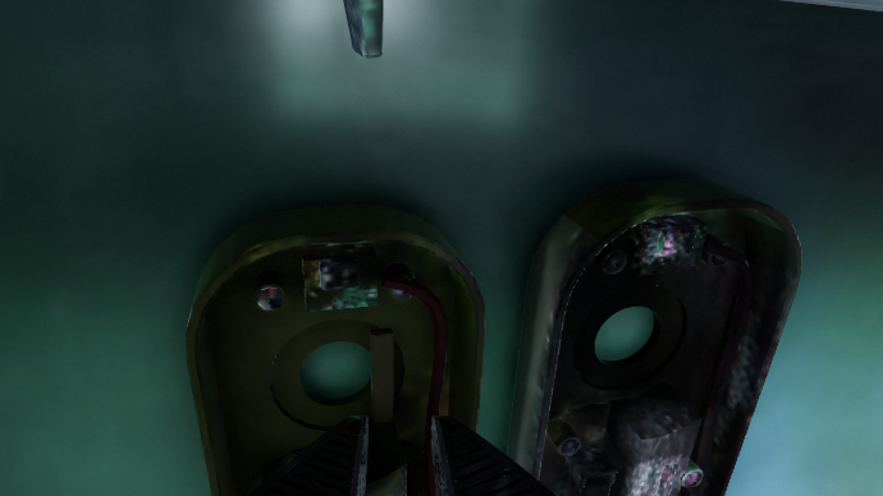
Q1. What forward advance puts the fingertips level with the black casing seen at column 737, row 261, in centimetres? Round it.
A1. 3 centimetres

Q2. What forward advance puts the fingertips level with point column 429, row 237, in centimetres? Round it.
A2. 1 centimetre

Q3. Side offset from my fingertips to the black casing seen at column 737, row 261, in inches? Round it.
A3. 4 inches to the right

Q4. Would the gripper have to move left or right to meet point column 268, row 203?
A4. left

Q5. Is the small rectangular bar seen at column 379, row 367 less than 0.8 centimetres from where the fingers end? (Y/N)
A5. N

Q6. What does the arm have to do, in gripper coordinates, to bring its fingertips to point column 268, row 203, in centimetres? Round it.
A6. 3 centimetres to the left, 5 centimetres up, 2 centimetres forward

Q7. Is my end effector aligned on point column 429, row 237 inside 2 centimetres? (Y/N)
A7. N

